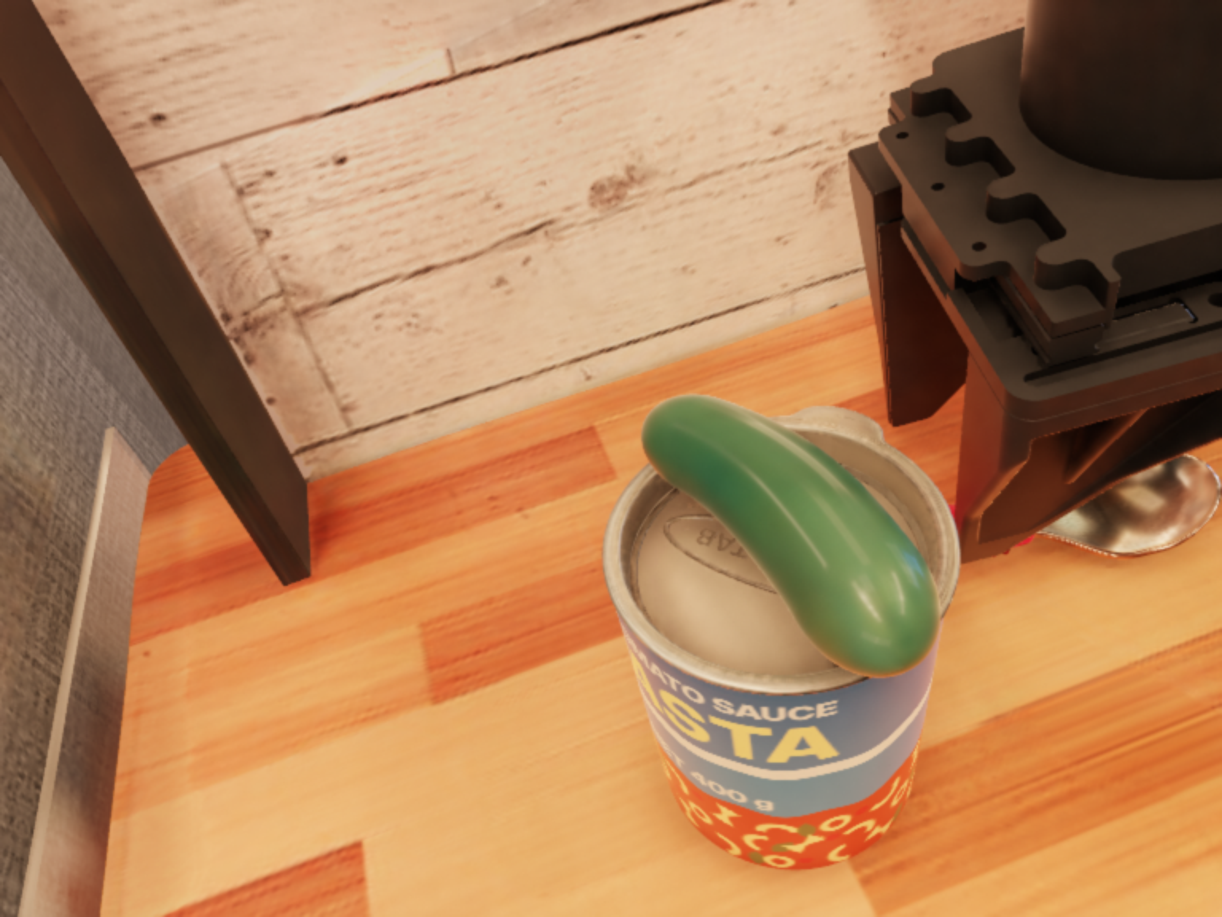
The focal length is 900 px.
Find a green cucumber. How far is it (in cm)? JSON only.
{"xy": [777, 515], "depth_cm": 14.3}
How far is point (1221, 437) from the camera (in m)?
0.182
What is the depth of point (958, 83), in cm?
18.4
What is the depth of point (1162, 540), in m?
0.240
